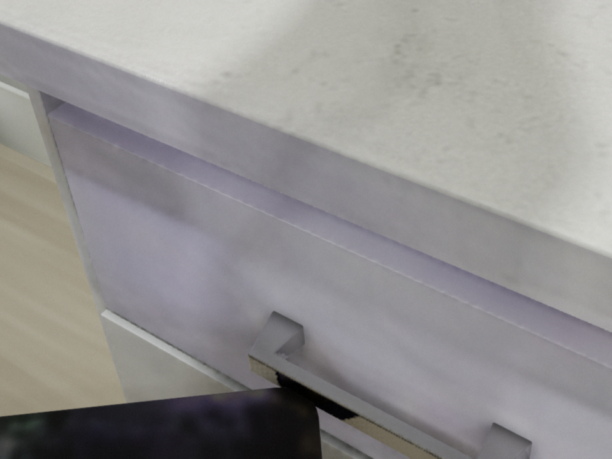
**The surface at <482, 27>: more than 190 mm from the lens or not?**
Yes.

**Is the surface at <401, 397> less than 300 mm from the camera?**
No.

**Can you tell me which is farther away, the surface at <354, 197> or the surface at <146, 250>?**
The surface at <146, 250>.

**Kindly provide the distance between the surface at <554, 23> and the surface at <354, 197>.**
130 mm.

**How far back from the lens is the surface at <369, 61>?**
410 mm.

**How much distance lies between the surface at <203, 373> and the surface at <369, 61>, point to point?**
265 mm.

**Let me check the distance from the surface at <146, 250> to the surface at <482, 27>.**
240 mm.

